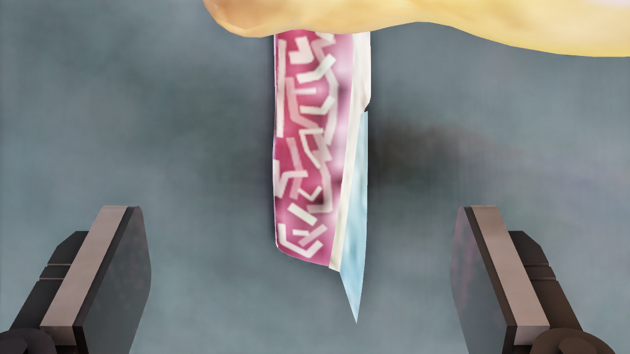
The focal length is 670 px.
Prompt: how far should the hand go to the side and up or down to be in front of the surface at [384, 316]
In mm, please. Format: JSON Count right and up as positive.
Response: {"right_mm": 24, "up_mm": -53}

Prompt: Would lining up on the surface at [342, 190] mean heading right? Format: JSON
Response: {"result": true}

Prompt: How much more must the gripper move forward for its fingers to be level with the surface at [442, 293], in mm? Format: JSON
Response: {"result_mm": 37}

Prompt: If the hand keeps moving straight where it points, how far until the fingertips are level with the surface at [384, 316], in mm? Format: JSON
Response: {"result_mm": 36}

Prompt: camera to the surface at [342, 190] distance pls
In mm, please. Format: JSON
Response: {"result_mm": 170}

